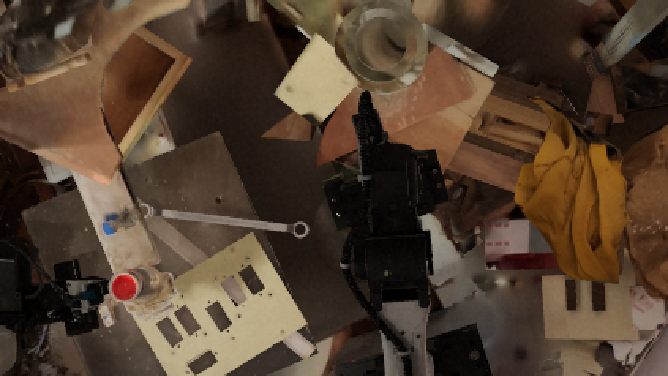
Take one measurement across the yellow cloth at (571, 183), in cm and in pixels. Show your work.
Physical size ≈ 23.7 cm
Opposite edges: (563, 271), (577, 127)
Size in pixels = √((577 − 563)² + (271 − 127)²) = 145 px
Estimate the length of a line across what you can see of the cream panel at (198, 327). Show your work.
Physical size ≈ 20.5 cm
Opposite edges: (154, 354), (279, 278)
Size in pixels = √((279 − 154)² + (354 − 278)²) = 146 px
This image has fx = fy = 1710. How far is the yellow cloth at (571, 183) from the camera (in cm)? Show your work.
Depth = focal length × physical size ÷ size in pixels = 1710 × 23.7 ÷ 145 = 279.5 cm
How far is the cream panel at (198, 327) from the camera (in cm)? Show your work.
Depth = focal length × physical size ÷ size in pixels = 1710 × 20.5 ÷ 146 = 240.1 cm
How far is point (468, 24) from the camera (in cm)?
271.5
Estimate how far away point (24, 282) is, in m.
2.290
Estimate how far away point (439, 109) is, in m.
2.542
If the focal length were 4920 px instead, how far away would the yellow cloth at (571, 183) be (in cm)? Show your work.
Depth = focal length × physical size ÷ size in pixels = 4920 × 23.7 ÷ 145 = 804.2 cm
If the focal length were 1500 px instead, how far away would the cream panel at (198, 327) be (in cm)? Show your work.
Depth = focal length × physical size ÷ size in pixels = 1500 × 20.5 ÷ 146 = 210.6 cm
